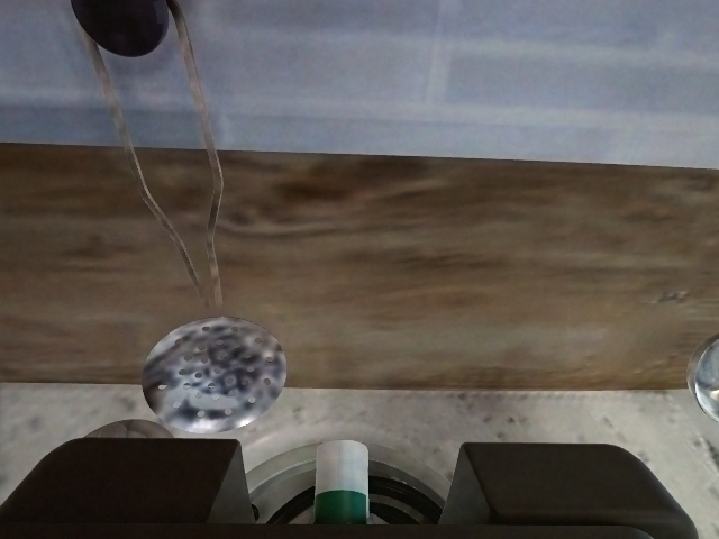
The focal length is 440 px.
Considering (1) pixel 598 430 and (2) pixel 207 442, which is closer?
(2) pixel 207 442

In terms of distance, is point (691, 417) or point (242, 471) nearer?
point (242, 471)

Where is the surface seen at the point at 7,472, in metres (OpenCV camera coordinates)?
(-0.156, 0.090, 0.197)

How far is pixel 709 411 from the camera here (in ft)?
0.558

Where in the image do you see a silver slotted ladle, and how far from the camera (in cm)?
(210, 423), 16.8 cm

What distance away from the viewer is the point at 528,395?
0.792 ft

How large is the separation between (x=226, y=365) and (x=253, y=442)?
0.225ft

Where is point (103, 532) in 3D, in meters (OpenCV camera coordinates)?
(-0.021, 0.021, 0.036)

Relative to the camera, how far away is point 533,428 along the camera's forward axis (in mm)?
226

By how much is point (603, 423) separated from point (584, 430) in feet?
0.041

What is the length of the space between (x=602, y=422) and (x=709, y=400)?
6.4 cm

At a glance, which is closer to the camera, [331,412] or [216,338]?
[216,338]

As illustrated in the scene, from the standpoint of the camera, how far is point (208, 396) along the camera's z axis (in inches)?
6.55

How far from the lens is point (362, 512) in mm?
134

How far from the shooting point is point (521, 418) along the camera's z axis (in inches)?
9.07

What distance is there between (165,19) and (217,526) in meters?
0.089

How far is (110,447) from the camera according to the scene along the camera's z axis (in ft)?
0.150

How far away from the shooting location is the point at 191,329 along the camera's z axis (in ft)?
0.498
